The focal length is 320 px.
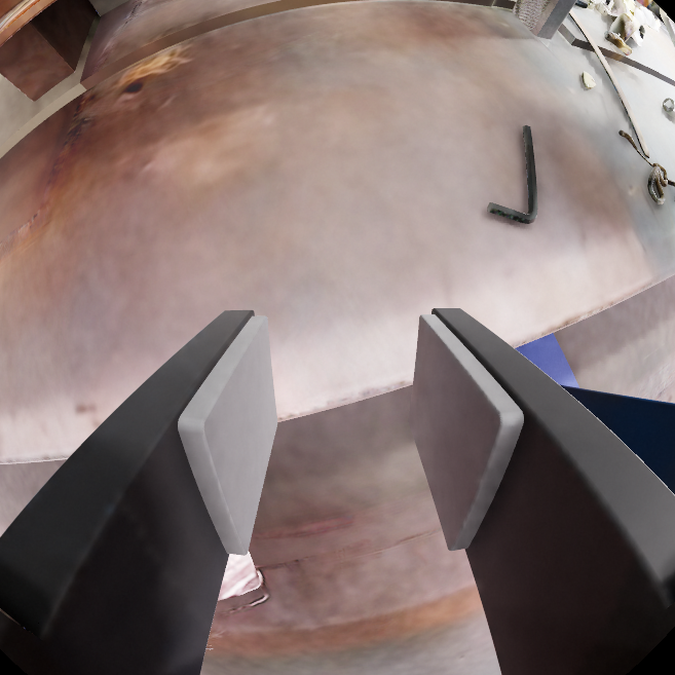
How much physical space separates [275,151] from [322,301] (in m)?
0.093

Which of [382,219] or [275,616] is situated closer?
[382,219]

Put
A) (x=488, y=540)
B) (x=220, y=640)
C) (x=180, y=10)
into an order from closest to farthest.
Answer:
(x=488, y=540)
(x=180, y=10)
(x=220, y=640)

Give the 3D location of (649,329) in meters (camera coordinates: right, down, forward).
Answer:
(1.106, -0.013, 0.736)

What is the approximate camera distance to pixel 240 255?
0.157 metres

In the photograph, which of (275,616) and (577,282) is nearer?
(577,282)

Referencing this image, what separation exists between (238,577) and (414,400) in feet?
1.611

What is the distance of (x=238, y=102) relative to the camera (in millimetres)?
159

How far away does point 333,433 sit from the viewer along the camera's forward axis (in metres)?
0.712

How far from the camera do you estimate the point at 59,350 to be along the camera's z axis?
0.154m

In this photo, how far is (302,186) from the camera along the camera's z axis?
15.8 centimetres

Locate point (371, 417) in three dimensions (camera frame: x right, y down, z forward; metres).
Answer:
(0.078, 0.185, 0.714)

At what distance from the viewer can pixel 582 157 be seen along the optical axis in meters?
0.163

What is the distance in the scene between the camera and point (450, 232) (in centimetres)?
15.9

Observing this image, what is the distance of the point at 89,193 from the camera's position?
0.156m

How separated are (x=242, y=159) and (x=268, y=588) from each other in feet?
3.275

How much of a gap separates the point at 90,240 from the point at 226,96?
0.433ft
